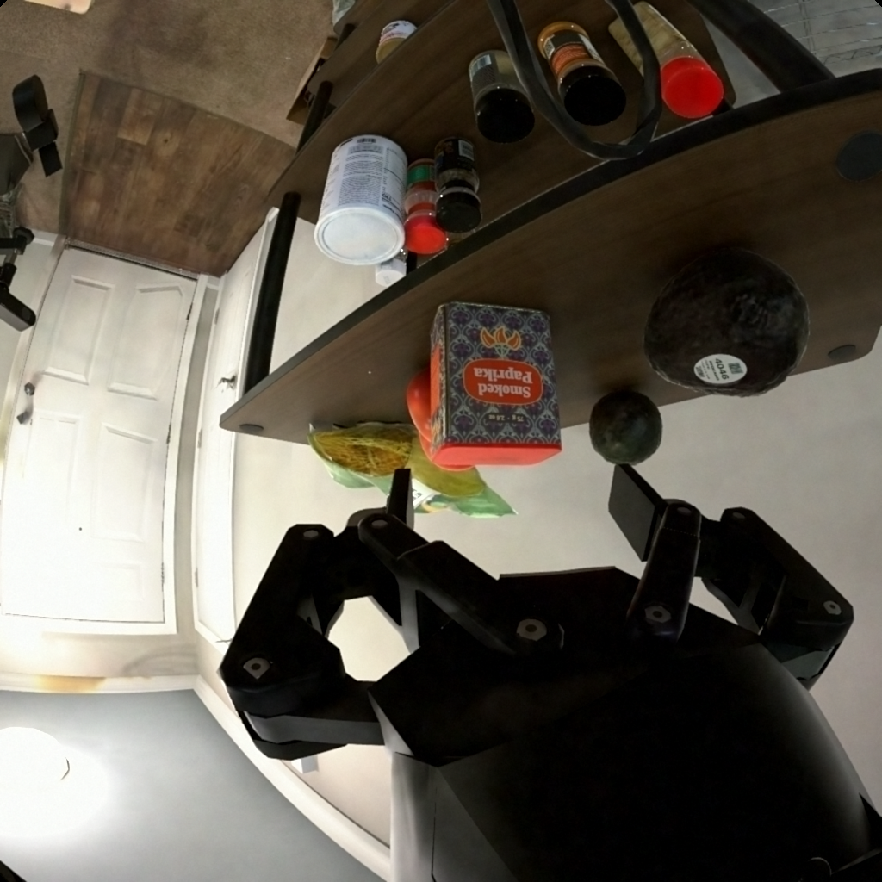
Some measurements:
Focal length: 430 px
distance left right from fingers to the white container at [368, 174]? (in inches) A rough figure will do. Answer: 4 left
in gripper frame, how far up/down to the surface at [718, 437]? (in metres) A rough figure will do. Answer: 0.07 down
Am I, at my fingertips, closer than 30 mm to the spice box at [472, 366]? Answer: no
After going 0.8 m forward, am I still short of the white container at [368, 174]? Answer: no
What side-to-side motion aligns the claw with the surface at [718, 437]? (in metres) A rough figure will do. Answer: 0.30 right
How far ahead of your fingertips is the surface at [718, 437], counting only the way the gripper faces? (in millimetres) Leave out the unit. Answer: 250
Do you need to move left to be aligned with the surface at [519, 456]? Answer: no
